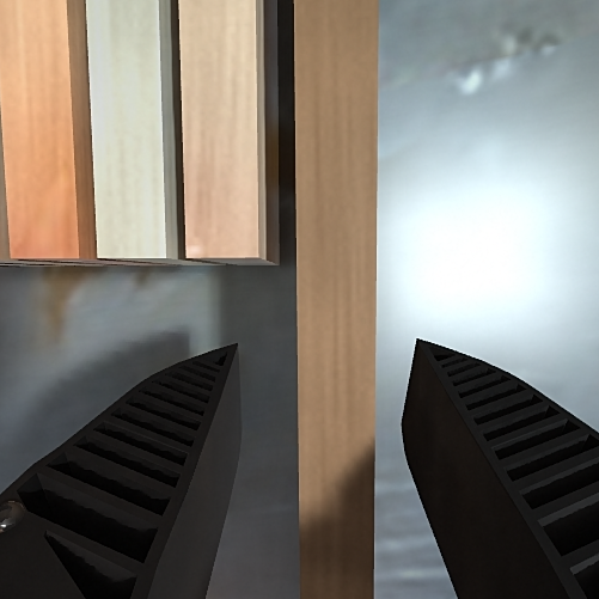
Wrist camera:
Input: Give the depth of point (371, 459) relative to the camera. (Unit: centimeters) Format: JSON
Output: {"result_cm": 7.8}
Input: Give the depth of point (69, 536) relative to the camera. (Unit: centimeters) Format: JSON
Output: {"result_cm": 4.7}
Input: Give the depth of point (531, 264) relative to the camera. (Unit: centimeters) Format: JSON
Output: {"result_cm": 13.8}
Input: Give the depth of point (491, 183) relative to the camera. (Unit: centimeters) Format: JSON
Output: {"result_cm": 13.6}
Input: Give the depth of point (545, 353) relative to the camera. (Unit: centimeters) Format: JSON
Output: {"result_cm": 14.0}
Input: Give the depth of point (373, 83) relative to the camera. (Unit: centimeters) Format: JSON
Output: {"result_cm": 7.4}
